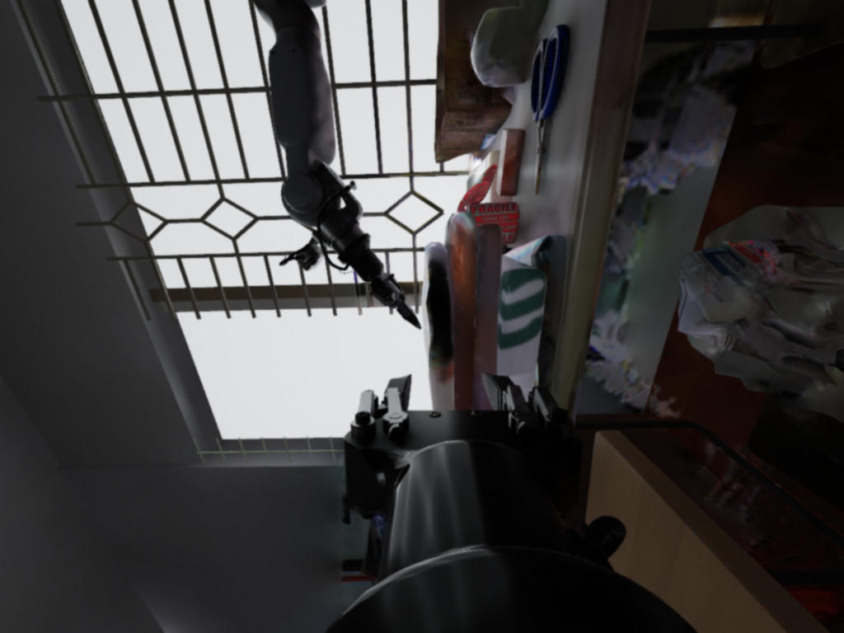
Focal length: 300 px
The left-right offset of the reddish-brown block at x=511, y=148 with respect to the end effector is 0.109 metres to the right.
Relative to where the gripper currently aims, the blue scissors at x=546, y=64 lie 0.117 metres to the right and 0.318 metres up.
Along the camera's viewing axis, the blue scissors are 0.338 metres out.
For the fingertips to be even with the reddish-brown block, the arm must advance 0.256 metres.
Relative to where the jaws point in the wrist view, the reddish-brown block is 0.276 metres up.
The surface at x=493, y=204 is located 0.360 metres from the end effector's fingertips.
Distance from the fingertips to the surface at x=776, y=241: 0.409 metres.
